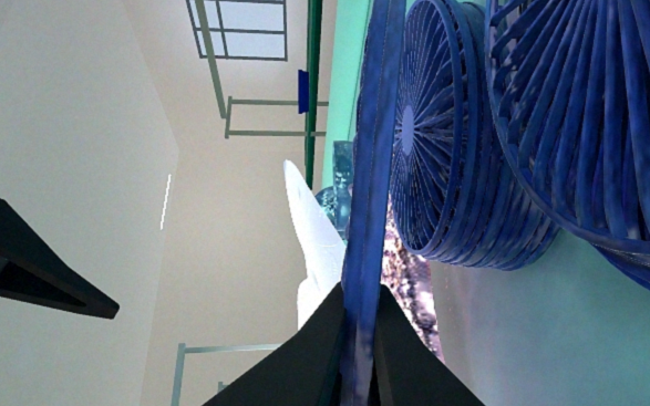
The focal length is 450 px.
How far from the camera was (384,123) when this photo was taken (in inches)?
3.55

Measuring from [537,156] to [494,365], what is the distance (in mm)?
187

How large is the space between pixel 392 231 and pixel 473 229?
0.155 m

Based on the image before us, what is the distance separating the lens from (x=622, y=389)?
0.159 m

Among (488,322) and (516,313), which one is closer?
(516,313)

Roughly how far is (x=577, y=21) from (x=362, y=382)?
0.102 metres

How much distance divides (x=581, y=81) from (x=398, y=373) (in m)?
0.086

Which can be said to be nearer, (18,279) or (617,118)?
(617,118)

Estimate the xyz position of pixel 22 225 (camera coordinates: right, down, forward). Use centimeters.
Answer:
(-14.1, 1.0, 22.2)

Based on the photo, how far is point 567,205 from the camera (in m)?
0.122

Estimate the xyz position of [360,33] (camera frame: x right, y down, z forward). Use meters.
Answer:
(0.067, -0.309, 0.807)

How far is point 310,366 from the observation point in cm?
6.9

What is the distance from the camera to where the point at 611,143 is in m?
0.096

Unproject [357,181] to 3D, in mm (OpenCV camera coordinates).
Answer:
(7, -4, 90)

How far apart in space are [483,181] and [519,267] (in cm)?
6.3

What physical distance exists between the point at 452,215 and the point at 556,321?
68mm

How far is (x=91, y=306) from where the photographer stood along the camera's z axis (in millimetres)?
244

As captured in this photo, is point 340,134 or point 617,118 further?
point 340,134

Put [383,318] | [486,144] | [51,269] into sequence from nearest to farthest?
[383,318], [486,144], [51,269]

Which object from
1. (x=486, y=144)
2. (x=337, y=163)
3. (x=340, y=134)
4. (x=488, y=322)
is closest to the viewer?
(x=486, y=144)

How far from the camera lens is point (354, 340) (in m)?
0.097

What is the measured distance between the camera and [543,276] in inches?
8.36

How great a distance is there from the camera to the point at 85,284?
235mm
